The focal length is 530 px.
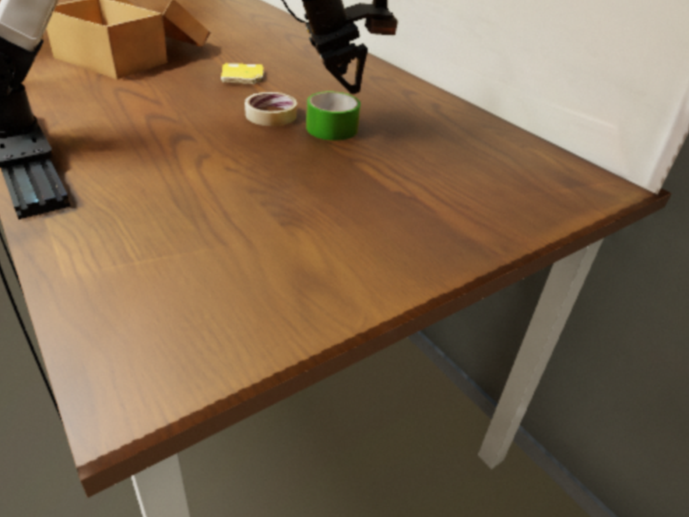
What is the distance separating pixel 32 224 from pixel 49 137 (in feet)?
0.777

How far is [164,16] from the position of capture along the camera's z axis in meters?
1.038

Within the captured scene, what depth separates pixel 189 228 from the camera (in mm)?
652

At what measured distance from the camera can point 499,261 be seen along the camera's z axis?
2.121ft

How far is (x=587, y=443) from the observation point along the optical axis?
1.165m

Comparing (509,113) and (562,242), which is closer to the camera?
(562,242)

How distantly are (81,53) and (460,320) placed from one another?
1049mm

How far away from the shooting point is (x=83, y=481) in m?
0.404

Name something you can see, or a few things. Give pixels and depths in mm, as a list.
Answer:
- beige tape roll (278,115): 883 mm
- green tape roll (343,112): 839 mm
- cardboard box (123,37): 977 mm

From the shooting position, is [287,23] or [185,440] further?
[287,23]

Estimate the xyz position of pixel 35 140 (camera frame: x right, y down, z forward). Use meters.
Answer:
(-0.439, -0.168, 0.741)

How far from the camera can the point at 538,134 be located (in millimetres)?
934

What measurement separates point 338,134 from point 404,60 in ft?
1.287

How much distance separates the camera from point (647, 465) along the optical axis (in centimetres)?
105.9

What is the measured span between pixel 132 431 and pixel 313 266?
0.260m

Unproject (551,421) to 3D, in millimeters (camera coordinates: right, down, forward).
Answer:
(466, 365, 1231)

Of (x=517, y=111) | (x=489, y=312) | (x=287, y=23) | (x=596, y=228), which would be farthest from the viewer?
(x=287, y=23)

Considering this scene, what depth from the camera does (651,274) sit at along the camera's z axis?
91.8cm
